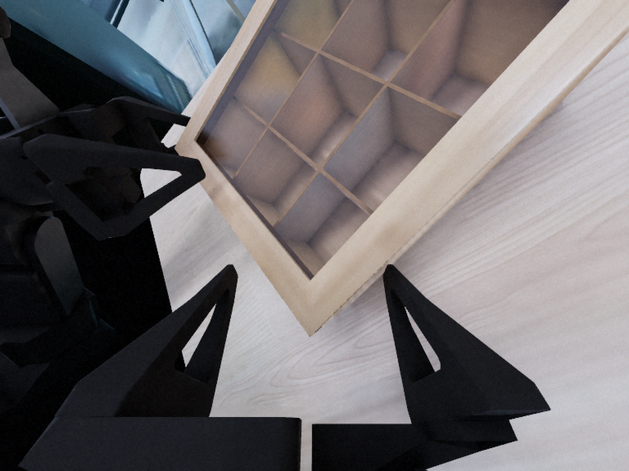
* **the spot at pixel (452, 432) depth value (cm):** 7.2
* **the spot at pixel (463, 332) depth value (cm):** 7.9
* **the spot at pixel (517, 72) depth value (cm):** 8.8
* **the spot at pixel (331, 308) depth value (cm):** 11.5
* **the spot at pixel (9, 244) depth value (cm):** 16.9
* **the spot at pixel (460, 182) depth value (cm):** 9.4
